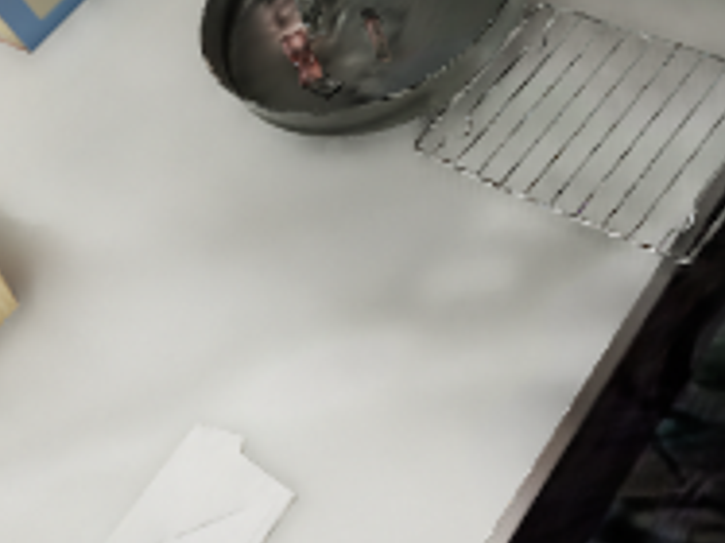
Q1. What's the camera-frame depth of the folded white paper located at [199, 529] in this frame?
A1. 660 millimetres.

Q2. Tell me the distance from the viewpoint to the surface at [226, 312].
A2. 756 millimetres.

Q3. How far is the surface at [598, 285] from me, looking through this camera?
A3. 655 millimetres.

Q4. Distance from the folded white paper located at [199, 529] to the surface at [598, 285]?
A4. 276 millimetres.

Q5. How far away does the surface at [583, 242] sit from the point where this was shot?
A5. 677 millimetres.

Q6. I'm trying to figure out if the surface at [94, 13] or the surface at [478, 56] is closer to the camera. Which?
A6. The surface at [478, 56].

